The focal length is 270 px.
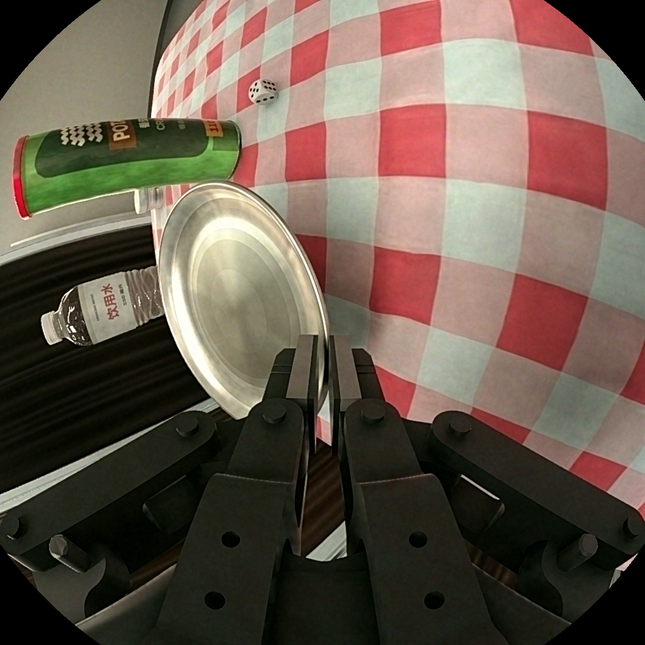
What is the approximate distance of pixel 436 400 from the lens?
155 millimetres

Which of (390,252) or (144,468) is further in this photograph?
(390,252)

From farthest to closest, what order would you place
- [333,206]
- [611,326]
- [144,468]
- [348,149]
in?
[333,206], [348,149], [611,326], [144,468]

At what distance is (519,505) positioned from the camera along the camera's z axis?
32 mm

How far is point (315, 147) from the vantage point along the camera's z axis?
154mm

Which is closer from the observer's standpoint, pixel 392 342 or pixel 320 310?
pixel 320 310

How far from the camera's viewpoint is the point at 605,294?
0.072 meters

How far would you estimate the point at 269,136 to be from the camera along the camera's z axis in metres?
0.179

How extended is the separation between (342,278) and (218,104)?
9.53 inches

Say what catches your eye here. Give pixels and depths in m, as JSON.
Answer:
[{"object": "clear water bottle", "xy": [96, 317], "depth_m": 0.194}, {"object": "white die", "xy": [259, 89], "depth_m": 0.146}, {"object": "green can", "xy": [94, 154], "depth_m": 0.116}]

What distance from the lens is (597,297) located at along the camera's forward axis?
0.249ft

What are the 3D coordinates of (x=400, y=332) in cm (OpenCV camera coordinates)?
(4.8, 0.6, 16.1)

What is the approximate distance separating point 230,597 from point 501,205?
0.150 meters

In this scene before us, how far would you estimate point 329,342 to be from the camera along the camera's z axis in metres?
0.087

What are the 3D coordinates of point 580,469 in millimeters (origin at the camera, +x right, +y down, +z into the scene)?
(155, 88, 91)

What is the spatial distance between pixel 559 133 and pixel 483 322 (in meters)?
0.104

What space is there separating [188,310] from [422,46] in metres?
0.221

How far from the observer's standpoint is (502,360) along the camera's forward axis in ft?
0.391
